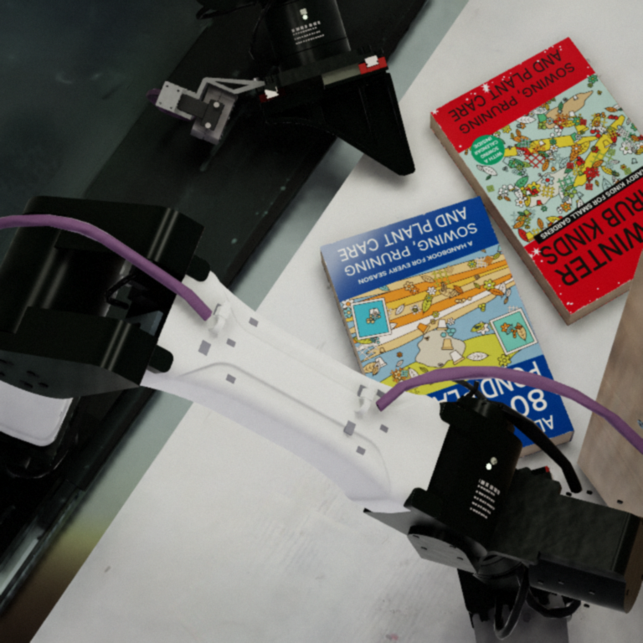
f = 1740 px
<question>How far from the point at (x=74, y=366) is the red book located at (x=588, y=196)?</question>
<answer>Roughly 1.9 ft</answer>
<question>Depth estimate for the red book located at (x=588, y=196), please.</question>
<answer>Roughly 4.4 ft</answer>
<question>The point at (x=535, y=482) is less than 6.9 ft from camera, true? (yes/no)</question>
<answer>Yes</answer>
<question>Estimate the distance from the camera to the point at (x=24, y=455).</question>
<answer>Roughly 3.8 ft</answer>
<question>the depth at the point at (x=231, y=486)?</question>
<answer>Roughly 4.2 ft</answer>
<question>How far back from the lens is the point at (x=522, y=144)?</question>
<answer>Roughly 4.4 ft</answer>
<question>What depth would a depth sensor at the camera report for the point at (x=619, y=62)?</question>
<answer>Roughly 4.6 ft</answer>
